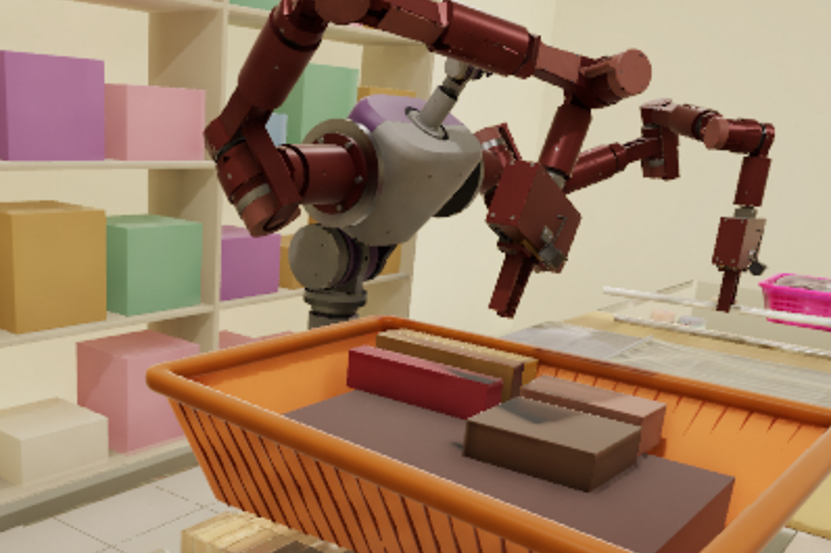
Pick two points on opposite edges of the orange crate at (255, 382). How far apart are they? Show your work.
Actual size: about 49.7 cm
Edge pixels: (173, 412), (772, 539)
Apparent size = sqrt((772 - 173)^2 + (539 - 412)^2) = 612 px
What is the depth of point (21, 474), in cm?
267.0
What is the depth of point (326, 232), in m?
1.614
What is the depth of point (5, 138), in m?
2.376
